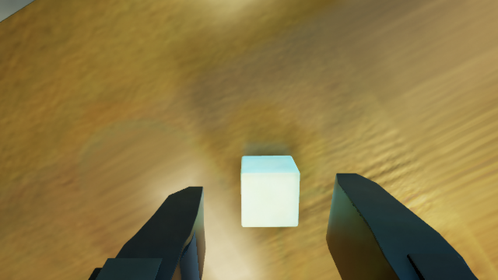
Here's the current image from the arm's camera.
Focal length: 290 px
Operator: With a tolerance of 27 mm, is the gripper pointed at the spot at pixel 249,33? Yes or no?
Robot: no
Operator: In the photo, does the spot at pixel 448,179 appear to the left of the hand? Yes or no?
Robot: no
Operator: In gripper coordinates, how is the small cube offset from the fingertips? (in millimeters) Leave out the unit. Use signs: + is left and up and forward.
Robot: [-1, +2, +11]
